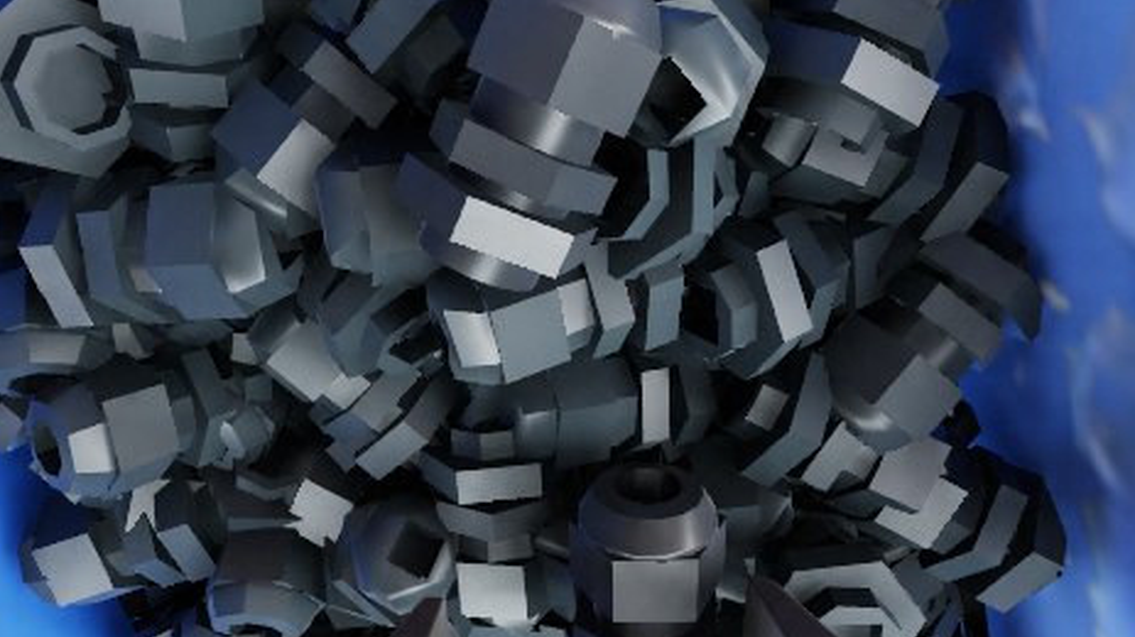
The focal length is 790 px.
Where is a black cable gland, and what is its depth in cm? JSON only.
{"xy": [655, 562], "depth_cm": 9.6}
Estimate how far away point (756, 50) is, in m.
0.088
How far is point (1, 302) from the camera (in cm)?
11.0
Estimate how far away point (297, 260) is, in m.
0.108
